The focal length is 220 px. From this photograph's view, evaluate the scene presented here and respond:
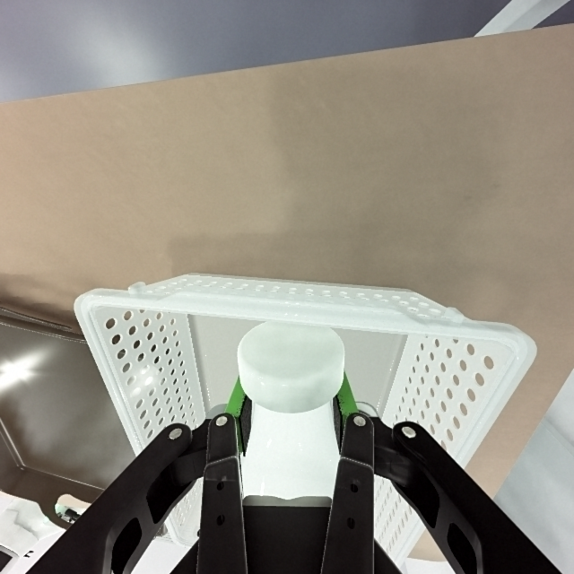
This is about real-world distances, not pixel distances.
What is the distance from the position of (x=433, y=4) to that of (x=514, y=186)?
1033mm

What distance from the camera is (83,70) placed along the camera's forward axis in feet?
2.821

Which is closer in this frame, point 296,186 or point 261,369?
point 261,369

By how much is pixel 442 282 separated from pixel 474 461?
0.721ft

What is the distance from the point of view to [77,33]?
32.11 inches

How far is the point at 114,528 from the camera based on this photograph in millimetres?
68

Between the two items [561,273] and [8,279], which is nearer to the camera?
[561,273]

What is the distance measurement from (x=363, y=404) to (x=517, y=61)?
0.189 metres

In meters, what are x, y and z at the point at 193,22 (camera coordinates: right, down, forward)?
(-0.326, -0.919, 0.765)

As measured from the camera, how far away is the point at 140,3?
0.761 metres

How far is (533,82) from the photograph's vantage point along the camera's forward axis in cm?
11.3

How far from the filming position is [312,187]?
145mm

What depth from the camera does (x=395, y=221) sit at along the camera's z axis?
147 millimetres

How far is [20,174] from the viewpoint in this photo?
0.541 ft

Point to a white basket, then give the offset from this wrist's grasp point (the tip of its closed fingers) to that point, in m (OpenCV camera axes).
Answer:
(385, 364), offset (0.082, 0.007, 0.045)

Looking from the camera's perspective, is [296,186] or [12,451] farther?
[12,451]

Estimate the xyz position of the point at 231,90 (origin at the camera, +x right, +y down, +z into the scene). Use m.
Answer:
(-0.032, -0.115, 0.129)

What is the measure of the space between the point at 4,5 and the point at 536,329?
1.748 metres
